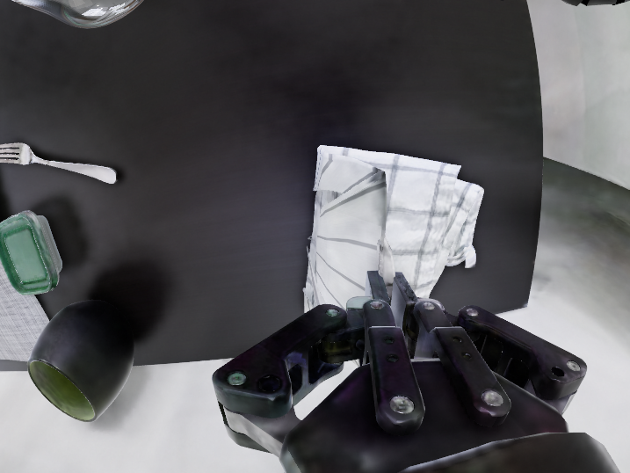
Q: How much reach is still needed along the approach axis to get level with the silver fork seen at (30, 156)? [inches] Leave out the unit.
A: 3.0
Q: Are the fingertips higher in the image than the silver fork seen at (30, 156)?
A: nope
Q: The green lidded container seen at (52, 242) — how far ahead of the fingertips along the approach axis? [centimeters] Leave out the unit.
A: 8.0
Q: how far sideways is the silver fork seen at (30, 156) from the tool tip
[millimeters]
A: left by 325
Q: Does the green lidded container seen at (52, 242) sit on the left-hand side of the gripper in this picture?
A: yep
